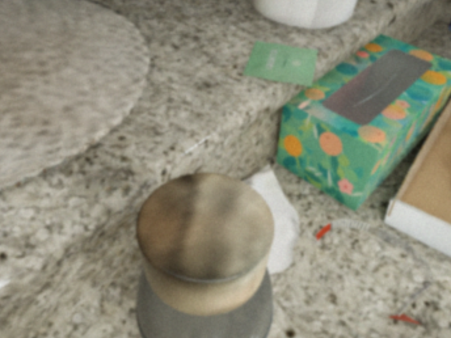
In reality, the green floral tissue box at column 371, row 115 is 148 mm wide.
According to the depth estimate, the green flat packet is 410 mm from the camera.
